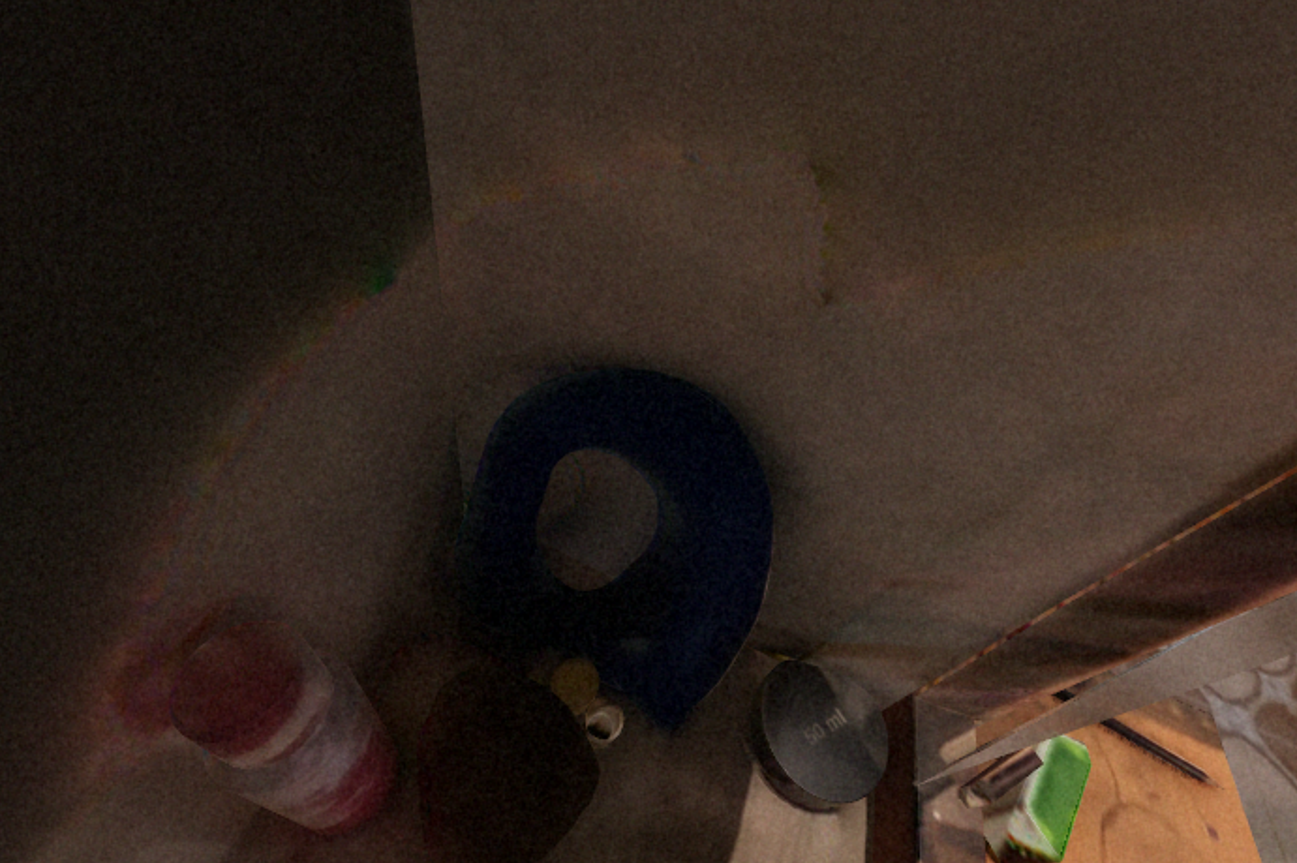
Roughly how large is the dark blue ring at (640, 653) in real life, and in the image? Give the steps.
True size: about 15.3 cm
Edge pixels: (484, 443), (761, 603)
Size in pixels = sqrt((761 - 484)^2 + (603 - 443)^2) = 320 px
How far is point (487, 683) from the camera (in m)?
0.24
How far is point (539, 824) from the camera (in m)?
0.22
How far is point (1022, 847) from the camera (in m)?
0.27
